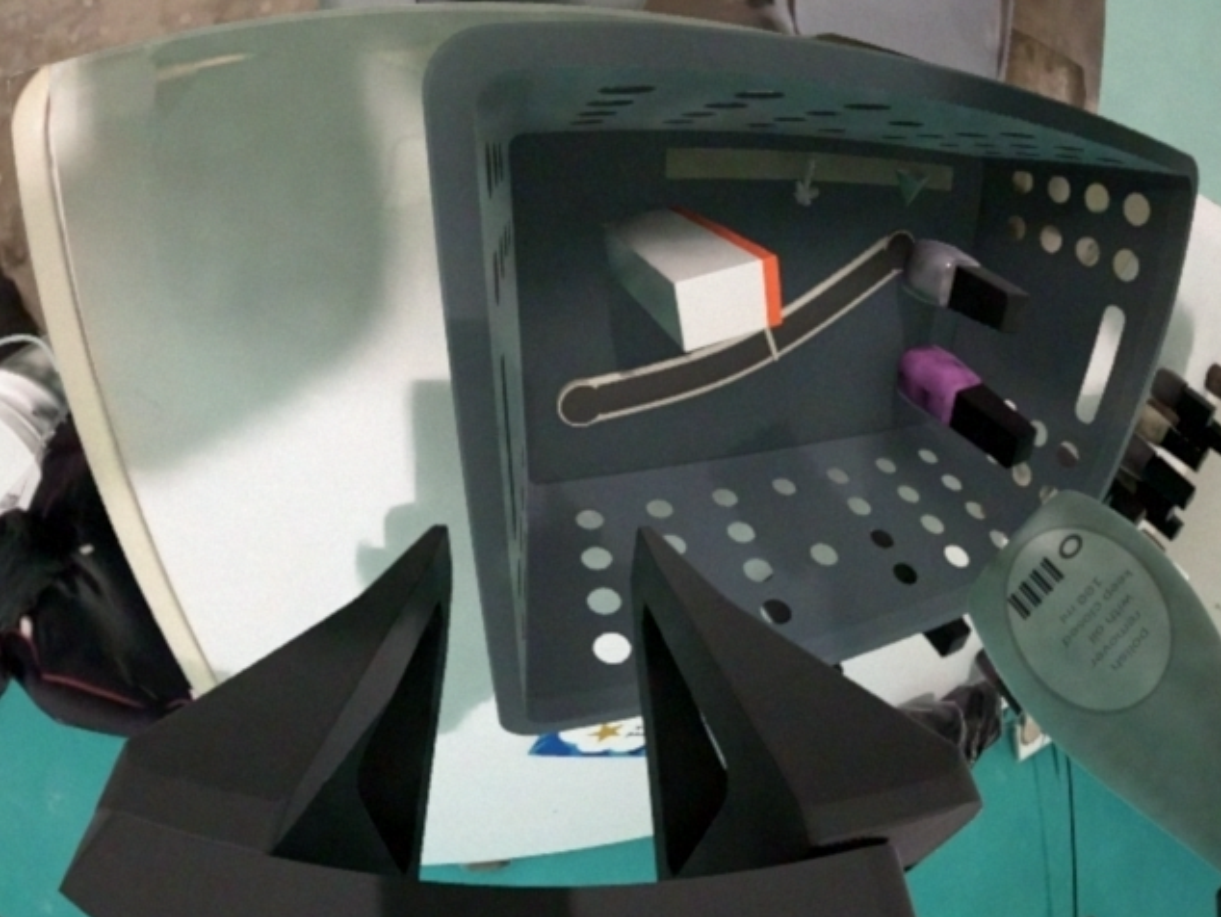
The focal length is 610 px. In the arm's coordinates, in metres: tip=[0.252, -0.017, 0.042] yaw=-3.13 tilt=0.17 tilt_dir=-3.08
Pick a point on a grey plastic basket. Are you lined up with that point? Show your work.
Grey plastic basket: at (727, 160)
Spot straight below the gripper: (510, 424)
Gap right in the picture ≈ 0.091 m
Gap up in the picture ≈ 0.061 m
Picture right, in the arm's axes = (cos(yaw), sin(yaw)) = (cos(-3.13), sin(-3.13)) = (-1.000, -0.012)
Picture up, in the arm's axes = (-sin(yaw), cos(yaw)) = (0.012, -1.000)
Move = gap right × picture right + gap up × picture up = 0.091 × (-1.000, -0.012) + 0.061 × (0.012, -1.000) = (-0.090, -0.062) m
Target = tip + move = (0.252, -0.017) + (-0.090, -0.062) = (0.162, -0.079) m
Length of the move = √((-0.090)² + (-0.062)²) = 0.109 m
Lined up (within 0.02 m)? 0.109 ≥ 0.02, so no
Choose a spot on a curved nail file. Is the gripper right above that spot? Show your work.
Curved nail file: at (782, 336)
Spot straight below the gripper: (510, 424)
Gap right in the picture ≈ 0.124 m
Gap up in the picture ≈ -0.009 m, after correcting for the viewing angle (in raw pixels, the point is above the landing spot)
Picture right, in the arm's axes = (cos(yaw), sin(yaw)) = (cos(-3.13), sin(-3.13)) = (-1.000, -0.012)
Picture up, in the arm's axes = (-sin(yaw), cos(yaw)) = (0.012, -1.000)
Move = gap right × picture right + gap up × picture up = 0.124 × (-1.000, -0.012) + (-0.009) × (0.012, -1.000) = (-0.124, 0.008) m
Target = tip + move = (0.252, -0.017) + (-0.124, 0.008) = (0.128, -0.009) m
Length of the move = √((-0.124)² + 0.008²) = 0.124 m
Lined up (within 0.02 m)? 0.124 ≥ 0.02, so no
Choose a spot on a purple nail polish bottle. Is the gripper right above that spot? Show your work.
Purple nail polish bottle: at (921, 382)
Spot straight below the gripper: (510, 424)
Gap right in the picture ≈ 0.198 m
Gap up in the picture ≈ -0.027 m, after correcting for the viewing angle (in raw pixels, the point is above the landing spot)
Picture right, in the arm's axes = (cos(yaw), sin(yaw)) = (cos(-3.13), sin(-3.13)) = (-1.000, -0.012)
Picture up, in the arm's axes = (-sin(yaw), cos(yaw)) = (0.012, -1.000)
Move = gap right × picture right + gap up × picture up = 0.198 × (-1.000, -0.012) + (-0.027) × (0.012, -1.000) = (-0.198, 0.025) m
Target = tip + move = (0.252, -0.017) + (-0.198, 0.025) = (0.054, 0.008) m
Length of the move = √((-0.198)² + 0.025²) = 0.200 m
Lined up (within 0.02 m)? 0.200 ≥ 0.02, so no
